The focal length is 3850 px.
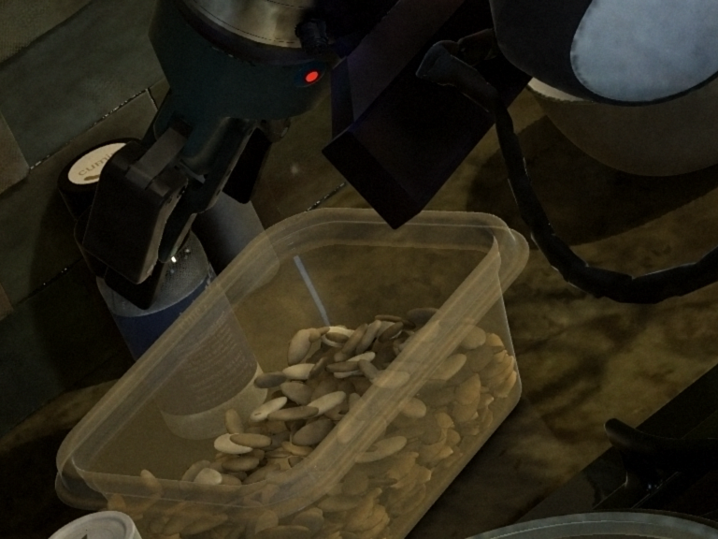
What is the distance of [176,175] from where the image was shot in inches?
56.47

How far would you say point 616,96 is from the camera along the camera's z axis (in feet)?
4.293

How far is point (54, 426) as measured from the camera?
5.377 feet

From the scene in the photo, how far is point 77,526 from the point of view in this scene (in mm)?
1380

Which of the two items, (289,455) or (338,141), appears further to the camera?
(289,455)

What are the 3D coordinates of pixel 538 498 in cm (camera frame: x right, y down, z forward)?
(6.8, 8.6, 145.2)

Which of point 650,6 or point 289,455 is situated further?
point 289,455

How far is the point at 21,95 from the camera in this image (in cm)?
162.0

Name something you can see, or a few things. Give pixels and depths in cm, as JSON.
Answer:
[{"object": "stove grate", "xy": [647, 483], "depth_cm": 136.4}]

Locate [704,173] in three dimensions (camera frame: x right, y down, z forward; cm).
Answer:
(14.4, -4.0, 160.8)

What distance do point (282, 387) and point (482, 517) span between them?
0.114 m

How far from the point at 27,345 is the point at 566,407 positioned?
10.54 inches

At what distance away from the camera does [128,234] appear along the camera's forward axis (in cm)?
144.6

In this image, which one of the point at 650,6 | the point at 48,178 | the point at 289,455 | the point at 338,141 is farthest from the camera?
the point at 48,178

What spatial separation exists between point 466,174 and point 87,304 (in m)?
0.176

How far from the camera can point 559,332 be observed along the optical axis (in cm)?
154.5

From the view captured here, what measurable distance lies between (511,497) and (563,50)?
23.5cm

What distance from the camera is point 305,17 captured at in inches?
53.99
